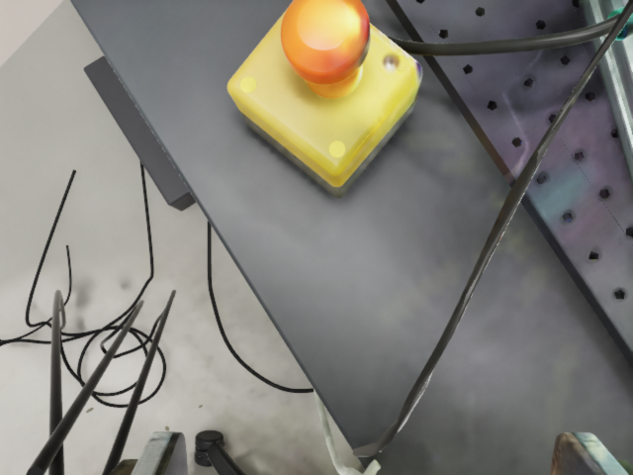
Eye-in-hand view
### find the forward offset of the stop button located at (327, 82) from the fingertips along the gripper's pointing direction
(1) 6.1 centimetres
(2) 11.0 centimetres
2

### On the wrist camera, does the arm need to shift up or down to be pointed dead at the stop button located at (327, 82)?
(1) up
(2) down
1

### Before approaching the spot at (250, 140), how far must I move horizontally and vertically to be lined up?
(1) right: 5.2 centimetres, then up: 5.9 centimetres
(2) right: 5.2 centimetres, then down: 5.9 centimetres
(3) left: 5.2 centimetres, then up: 5.9 centimetres
(4) left: 5.2 centimetres, then down: 5.9 centimetres
3

### how far to strafe and how far to raise or lower to aim at the spot at (384, 435)
(1) right: 1.7 centimetres, then down: 5.9 centimetres
(2) right: 1.7 centimetres, then up: 5.9 centimetres
1

### Describe the move, relative to the hand, that would put the fingertips at the spot at (539, 216).
(1) right: 11.3 centimetres, then up: 1.9 centimetres, then forward: 15.5 centimetres
(2) left: 11.3 centimetres, then up: 1.9 centimetres, then forward: 15.5 centimetres
1

### Along the gripper's pointing direction, how far is the fingertip plane from the spot at (384, 435)?
(1) 4.2 centimetres
(2) 7.0 centimetres
2

